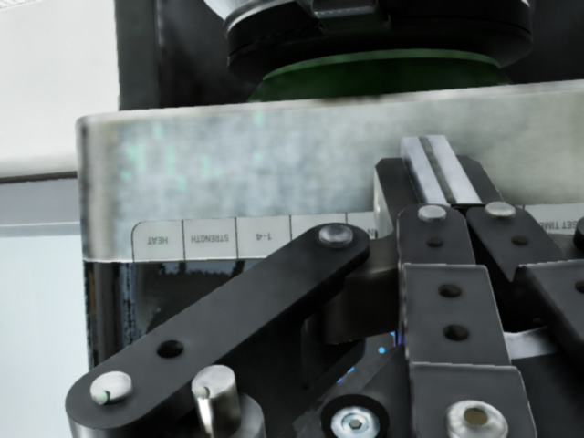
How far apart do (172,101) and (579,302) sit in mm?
220

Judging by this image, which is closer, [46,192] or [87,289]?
[87,289]

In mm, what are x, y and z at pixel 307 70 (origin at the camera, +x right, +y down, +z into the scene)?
(5, -50, 228)

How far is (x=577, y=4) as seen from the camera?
27.6 cm

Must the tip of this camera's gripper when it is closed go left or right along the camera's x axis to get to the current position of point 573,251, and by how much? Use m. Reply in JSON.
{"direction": "right", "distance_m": 0.018}

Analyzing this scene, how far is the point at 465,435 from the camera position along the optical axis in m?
0.067

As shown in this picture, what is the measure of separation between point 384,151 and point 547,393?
0.374 feet

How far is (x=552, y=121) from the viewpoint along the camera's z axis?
0.606ft

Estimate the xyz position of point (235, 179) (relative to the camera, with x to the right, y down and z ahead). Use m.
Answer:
(-0.016, -0.012, 0.199)

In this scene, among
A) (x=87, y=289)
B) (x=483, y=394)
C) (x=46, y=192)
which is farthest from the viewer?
(x=46, y=192)

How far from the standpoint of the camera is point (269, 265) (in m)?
0.113

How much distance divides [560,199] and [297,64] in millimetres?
98

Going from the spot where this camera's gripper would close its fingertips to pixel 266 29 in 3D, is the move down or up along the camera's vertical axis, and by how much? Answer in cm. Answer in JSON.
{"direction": "up", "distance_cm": 5.2}

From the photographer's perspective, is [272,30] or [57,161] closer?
[272,30]

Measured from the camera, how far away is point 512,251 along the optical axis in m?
0.113

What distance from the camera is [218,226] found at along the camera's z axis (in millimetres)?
199

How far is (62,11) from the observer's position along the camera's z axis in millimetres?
781

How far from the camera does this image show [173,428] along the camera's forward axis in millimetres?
94

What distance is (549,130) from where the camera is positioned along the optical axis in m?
0.185

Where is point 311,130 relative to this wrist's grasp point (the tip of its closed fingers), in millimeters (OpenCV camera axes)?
(-26, -14, 27)

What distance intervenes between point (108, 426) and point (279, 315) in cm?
3.0

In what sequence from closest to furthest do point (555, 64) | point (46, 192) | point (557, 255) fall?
point (557, 255) < point (555, 64) < point (46, 192)

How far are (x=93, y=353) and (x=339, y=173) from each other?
0.320 feet

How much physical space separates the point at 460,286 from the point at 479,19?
0.485 ft

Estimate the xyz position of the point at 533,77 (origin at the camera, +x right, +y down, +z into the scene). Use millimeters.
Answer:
(109, -64, 305)

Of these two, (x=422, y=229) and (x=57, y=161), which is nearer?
(x=422, y=229)

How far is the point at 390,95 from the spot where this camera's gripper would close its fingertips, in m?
0.034
